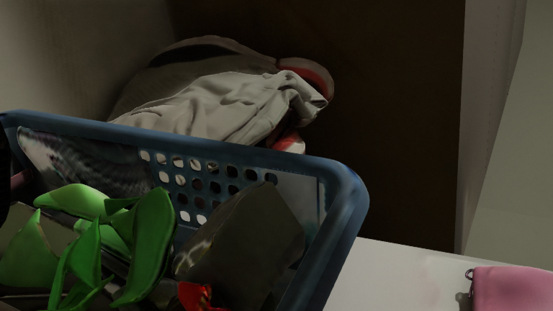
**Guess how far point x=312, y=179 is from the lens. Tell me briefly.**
Roughly 30.0cm.

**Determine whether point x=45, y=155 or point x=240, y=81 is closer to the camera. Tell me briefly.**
Should be point x=45, y=155.

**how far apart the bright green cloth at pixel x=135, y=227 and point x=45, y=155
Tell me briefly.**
Straight line: 12.3cm.

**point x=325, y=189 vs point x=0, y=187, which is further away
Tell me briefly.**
Point x=325, y=189 is deeper.

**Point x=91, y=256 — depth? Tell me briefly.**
I'd estimate 28.2cm.

